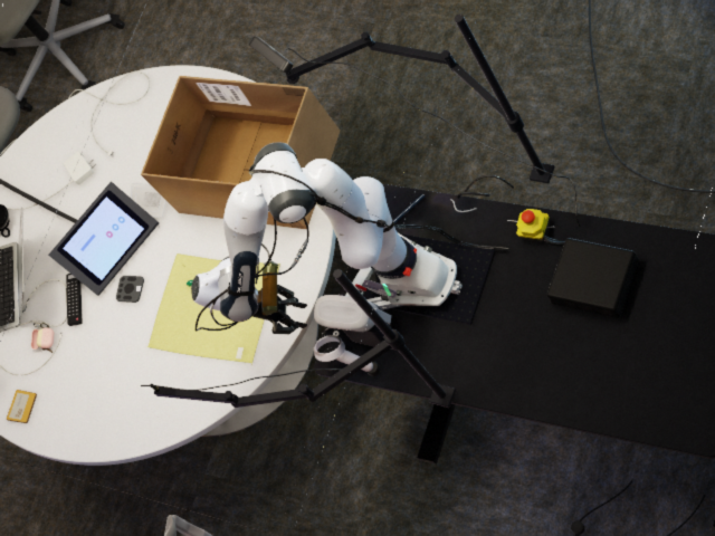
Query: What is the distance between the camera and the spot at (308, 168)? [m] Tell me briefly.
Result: The scene depth at the spot at (308, 168) is 4.08 metres.
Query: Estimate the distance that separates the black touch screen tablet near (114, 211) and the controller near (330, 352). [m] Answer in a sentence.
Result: The actual distance between the black touch screen tablet near (114, 211) and the controller near (330, 352) is close to 1.02 metres.
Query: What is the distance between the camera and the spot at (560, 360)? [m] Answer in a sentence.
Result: Looking through the camera, the spot at (560, 360) is about 4.38 metres away.
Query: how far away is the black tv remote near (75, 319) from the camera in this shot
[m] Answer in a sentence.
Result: The camera is separated from the black tv remote near (75, 319) by 5.10 metres.
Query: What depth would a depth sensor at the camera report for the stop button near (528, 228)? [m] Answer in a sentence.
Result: The estimated depth of the stop button near (528, 228) from the camera is 4.50 metres.
